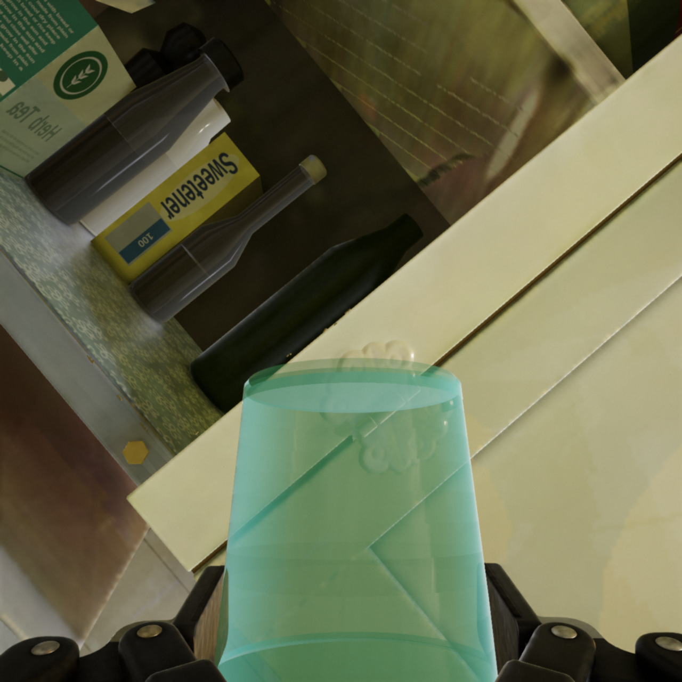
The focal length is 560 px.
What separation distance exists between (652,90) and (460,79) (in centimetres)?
14.3

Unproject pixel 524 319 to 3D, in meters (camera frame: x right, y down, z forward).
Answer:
(0.085, -0.010, 0.263)

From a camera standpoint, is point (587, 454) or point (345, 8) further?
point (345, 8)

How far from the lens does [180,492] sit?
0.830ft

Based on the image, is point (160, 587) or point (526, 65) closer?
point (526, 65)

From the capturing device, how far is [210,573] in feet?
0.500

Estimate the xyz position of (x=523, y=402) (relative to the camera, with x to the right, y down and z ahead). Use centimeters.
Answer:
(8.5, 2.9, 26.2)

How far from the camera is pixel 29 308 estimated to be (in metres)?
0.273

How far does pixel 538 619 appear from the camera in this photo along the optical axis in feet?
0.409

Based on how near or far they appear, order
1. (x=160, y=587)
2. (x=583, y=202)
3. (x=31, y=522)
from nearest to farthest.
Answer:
(x=583, y=202) < (x=31, y=522) < (x=160, y=587)

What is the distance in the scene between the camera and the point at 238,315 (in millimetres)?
571

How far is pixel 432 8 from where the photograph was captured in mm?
351

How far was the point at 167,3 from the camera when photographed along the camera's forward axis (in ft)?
1.890

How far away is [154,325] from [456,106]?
28.6 centimetres

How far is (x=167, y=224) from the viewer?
1.583 feet

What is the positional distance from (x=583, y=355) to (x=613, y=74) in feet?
0.491

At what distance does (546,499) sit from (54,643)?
0.723 ft

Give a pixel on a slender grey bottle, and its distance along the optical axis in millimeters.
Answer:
(205, 250), 468 millimeters
